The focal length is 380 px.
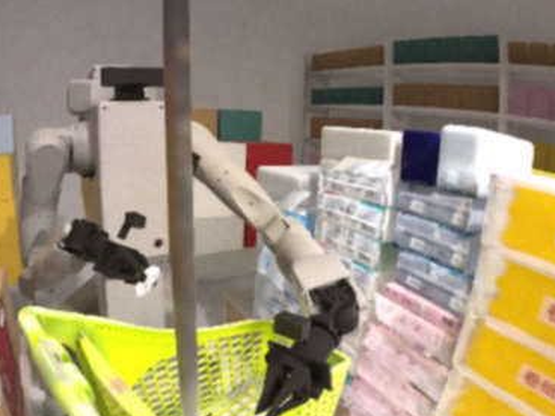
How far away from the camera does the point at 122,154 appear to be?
0.88 metres

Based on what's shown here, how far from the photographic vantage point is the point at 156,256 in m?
0.99

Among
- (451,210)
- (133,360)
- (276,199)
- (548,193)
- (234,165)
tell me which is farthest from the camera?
(276,199)

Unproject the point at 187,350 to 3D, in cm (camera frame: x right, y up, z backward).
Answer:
(-6.9, -11.3, -27.7)

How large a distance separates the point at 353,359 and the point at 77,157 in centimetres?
97.3

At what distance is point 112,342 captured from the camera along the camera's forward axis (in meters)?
0.58

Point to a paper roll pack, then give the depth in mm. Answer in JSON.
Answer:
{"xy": [552, 232], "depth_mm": 499}

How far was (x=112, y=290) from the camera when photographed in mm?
982

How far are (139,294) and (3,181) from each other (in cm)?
148.8

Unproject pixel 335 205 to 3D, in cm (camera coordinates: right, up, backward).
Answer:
(17.0, 0.8, -109.1)

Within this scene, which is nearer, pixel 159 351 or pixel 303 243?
pixel 159 351

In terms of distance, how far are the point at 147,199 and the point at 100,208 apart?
12.6 centimetres

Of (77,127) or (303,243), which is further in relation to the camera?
(77,127)

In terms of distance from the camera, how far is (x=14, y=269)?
1656 millimetres

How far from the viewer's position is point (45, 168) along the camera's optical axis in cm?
83.6

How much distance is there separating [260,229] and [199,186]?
132.4cm

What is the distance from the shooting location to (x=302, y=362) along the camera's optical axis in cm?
49.2

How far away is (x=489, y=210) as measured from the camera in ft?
1.99
